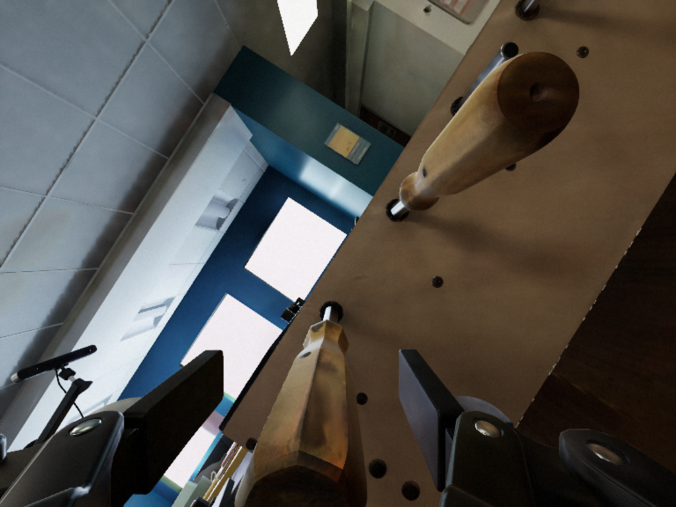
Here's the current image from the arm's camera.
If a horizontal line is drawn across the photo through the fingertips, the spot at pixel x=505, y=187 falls above it.
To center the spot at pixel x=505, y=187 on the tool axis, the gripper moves 21.7 cm to the right and 13.2 cm up.
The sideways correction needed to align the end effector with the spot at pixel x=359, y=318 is 3.8 cm to the right.
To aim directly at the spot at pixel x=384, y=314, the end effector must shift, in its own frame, down.
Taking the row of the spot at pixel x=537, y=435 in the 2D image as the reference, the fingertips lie above it.
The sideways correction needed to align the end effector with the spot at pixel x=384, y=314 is 6.8 cm to the right.
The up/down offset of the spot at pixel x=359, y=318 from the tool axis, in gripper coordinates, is 2.9 cm down.
